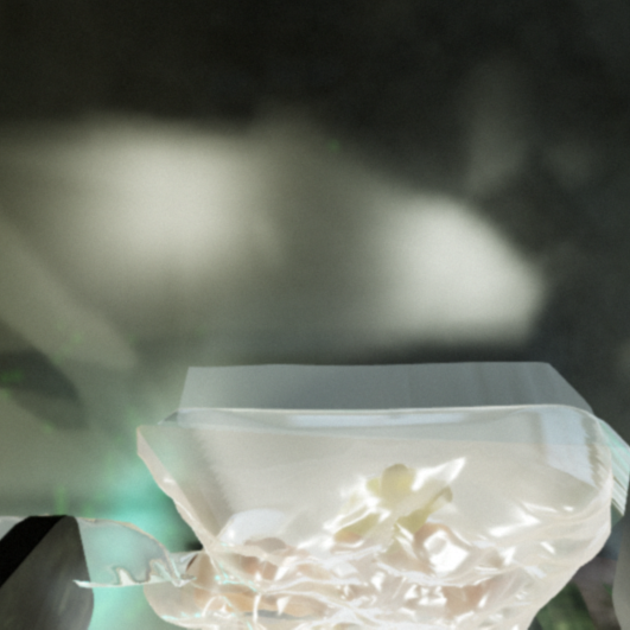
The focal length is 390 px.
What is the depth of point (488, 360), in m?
0.062
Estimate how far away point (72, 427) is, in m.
0.075
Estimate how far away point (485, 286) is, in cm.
5.4
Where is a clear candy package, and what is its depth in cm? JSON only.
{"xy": [452, 456], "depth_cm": 5.1}
